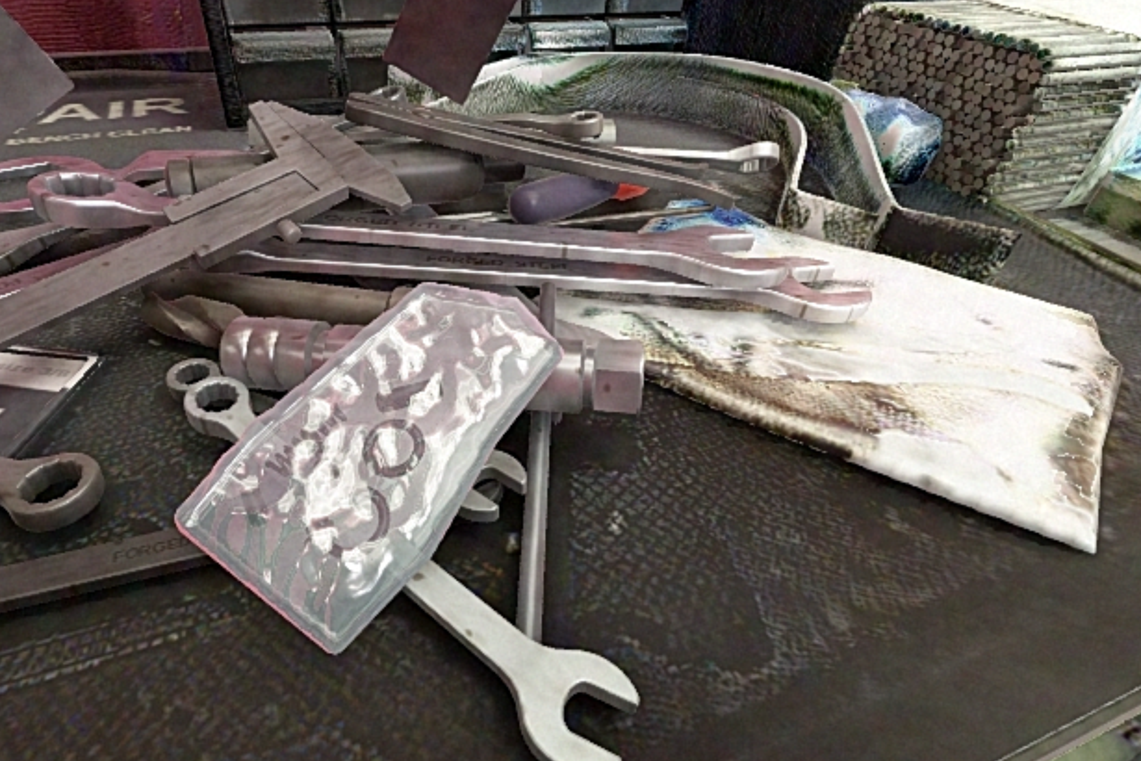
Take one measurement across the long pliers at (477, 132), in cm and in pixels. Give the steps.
Real span ≈ 15.5 cm
Opposite edges: (346, 102), (717, 187)
Span in pixels = √((717 - 346)² + (187 - 102)²) = 381 px
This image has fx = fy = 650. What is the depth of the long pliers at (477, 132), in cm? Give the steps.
Depth = focal length · real span / span in pixels = 650 · 15.5 / 381 = 26.4 cm
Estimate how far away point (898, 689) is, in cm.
12.2
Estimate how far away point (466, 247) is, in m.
0.218
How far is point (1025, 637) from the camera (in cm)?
13.1
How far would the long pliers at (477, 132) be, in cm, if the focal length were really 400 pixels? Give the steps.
Depth = focal length · real span / span in pixels = 400 · 15.5 / 381 = 16.3 cm
